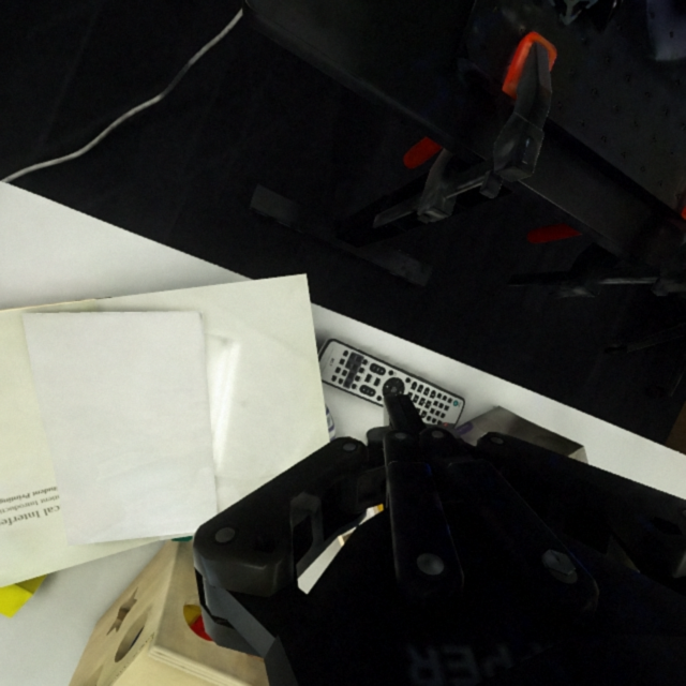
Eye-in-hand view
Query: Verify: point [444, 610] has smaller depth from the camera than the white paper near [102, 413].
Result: yes
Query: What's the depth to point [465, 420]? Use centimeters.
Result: About 48.0 cm from the camera.
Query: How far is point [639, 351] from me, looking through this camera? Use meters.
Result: About 1.629 m.
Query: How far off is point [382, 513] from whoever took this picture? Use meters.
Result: Around 0.090 m.
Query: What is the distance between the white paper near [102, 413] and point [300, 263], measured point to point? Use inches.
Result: Just about 34.6 in.
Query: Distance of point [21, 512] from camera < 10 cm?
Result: no
